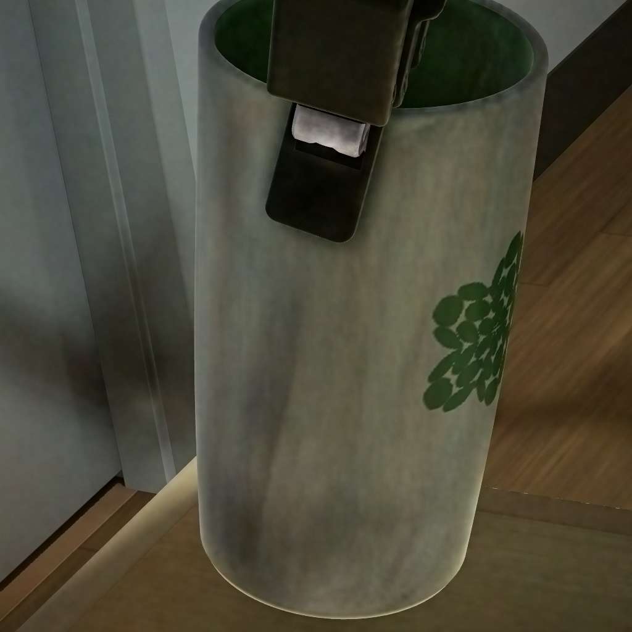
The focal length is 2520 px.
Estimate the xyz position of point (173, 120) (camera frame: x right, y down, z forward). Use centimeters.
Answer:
(-12.0, -16.6, 213.3)

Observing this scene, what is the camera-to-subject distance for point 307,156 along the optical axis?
0.578 metres

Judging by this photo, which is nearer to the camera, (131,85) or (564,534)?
(564,534)

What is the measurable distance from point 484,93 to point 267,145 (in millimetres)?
80

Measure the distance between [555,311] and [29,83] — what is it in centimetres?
65.0

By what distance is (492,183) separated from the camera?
59.7 cm

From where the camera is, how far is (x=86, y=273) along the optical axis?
7.266ft

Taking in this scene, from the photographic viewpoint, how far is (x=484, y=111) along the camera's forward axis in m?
0.584

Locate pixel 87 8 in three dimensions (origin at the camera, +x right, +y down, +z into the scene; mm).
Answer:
(-189, -255, 2090)

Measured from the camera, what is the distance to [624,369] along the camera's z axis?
2389 millimetres

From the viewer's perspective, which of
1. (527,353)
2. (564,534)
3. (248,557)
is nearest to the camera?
(248,557)

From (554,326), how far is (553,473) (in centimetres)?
27.9

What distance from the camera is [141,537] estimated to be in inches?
30.58

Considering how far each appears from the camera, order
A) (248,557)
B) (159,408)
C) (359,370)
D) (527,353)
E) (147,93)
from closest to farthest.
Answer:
(359,370) < (248,557) < (147,93) < (159,408) < (527,353)

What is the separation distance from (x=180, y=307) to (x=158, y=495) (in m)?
1.398

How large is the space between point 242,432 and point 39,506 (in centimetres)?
159.1

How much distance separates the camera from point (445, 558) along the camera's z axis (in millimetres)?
660

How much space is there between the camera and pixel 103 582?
2.479ft

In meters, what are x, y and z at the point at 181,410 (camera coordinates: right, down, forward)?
(-0.121, 0.084, 2.255)

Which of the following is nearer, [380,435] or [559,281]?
[380,435]

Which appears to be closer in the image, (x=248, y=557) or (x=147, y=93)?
(x=248, y=557)

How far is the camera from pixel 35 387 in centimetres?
217.7

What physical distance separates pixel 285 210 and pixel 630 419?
1746 mm
